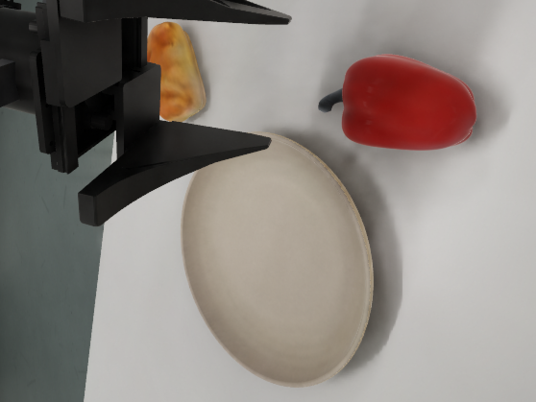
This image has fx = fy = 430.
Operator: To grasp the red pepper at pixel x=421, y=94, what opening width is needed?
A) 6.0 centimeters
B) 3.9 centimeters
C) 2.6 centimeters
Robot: A
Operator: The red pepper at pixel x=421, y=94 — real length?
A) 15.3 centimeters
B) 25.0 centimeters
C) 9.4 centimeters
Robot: C
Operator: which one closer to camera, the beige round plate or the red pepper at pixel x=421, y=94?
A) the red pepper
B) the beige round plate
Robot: A
